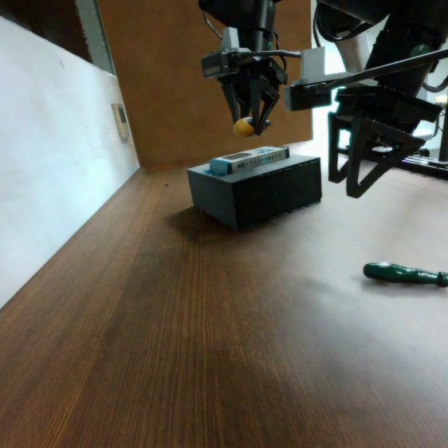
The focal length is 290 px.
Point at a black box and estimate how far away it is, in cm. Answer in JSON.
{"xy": [279, 181], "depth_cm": 48.0}
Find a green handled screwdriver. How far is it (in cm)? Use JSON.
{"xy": [385, 269], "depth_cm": 28.3}
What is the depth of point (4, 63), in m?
0.434
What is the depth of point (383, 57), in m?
0.266
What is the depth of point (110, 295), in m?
0.338
